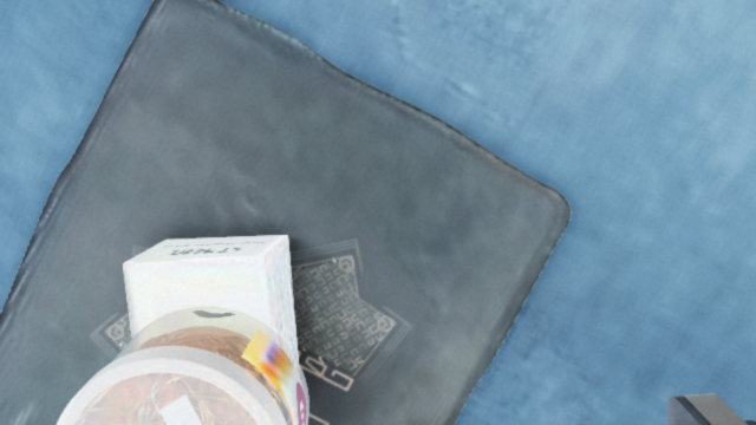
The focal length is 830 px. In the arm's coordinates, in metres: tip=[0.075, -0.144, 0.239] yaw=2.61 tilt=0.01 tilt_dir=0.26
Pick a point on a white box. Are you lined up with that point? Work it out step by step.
White box: pixel (249, 282)
Going straight down, the gripper lands at: (403, 224)
Error right in the image ≈ -0.064 m
Error up in the image ≈ -0.010 m
Image right, in the arm's axes = (cos(yaw), sin(yaw)) = (cos(2.61), sin(2.61)) = (-0.862, 0.507)
Image up, in the arm's axes = (-sin(yaw), cos(yaw)) = (-0.507, -0.862)
Move = error right · image right + error up · image up = -0.064 · (-0.862, 0.507) + (-0.010) · (-0.507, -0.862) = (0.060, -0.024) m
Target = tip + move = (0.075, -0.144) + (0.060, -0.024) = (0.135, -0.168) m
Length of the move = √(0.060² + (-0.024)²) = 0.065 m
Lined up (within 0.02 m)? 0.065 ≥ 0.02, so no
